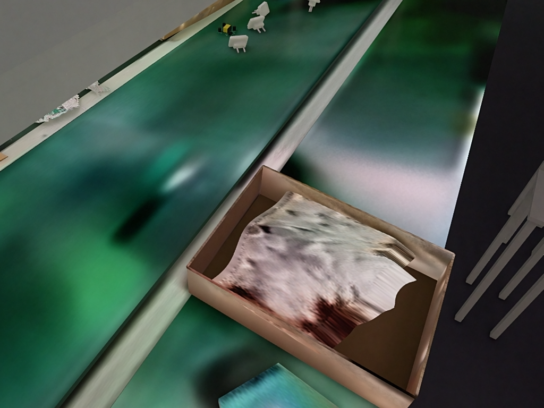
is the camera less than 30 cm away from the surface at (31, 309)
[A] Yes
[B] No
B
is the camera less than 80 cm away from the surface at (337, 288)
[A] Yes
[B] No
A
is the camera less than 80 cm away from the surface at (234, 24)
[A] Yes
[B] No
B
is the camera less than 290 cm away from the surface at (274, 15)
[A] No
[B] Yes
B
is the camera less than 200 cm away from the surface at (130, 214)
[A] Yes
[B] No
A
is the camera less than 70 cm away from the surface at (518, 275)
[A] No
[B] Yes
A
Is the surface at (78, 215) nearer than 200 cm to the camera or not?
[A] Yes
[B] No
A
